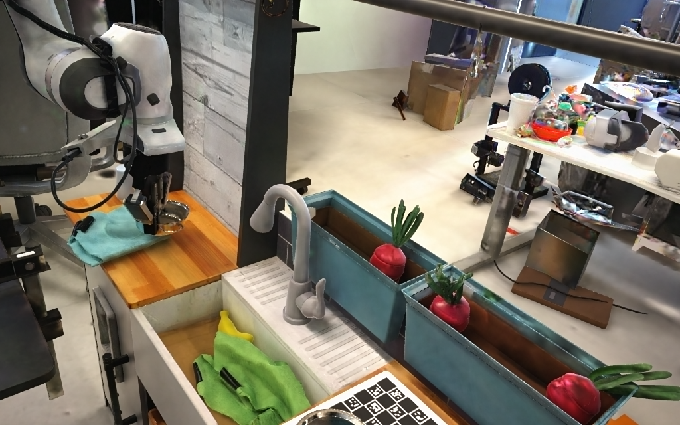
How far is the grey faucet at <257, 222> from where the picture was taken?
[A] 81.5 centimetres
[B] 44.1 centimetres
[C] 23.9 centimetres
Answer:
A
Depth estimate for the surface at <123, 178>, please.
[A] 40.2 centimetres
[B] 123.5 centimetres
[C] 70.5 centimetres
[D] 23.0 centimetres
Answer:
C
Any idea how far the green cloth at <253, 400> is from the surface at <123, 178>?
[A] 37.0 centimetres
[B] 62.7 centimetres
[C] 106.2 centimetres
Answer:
A
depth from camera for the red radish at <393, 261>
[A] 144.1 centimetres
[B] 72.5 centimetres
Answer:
B
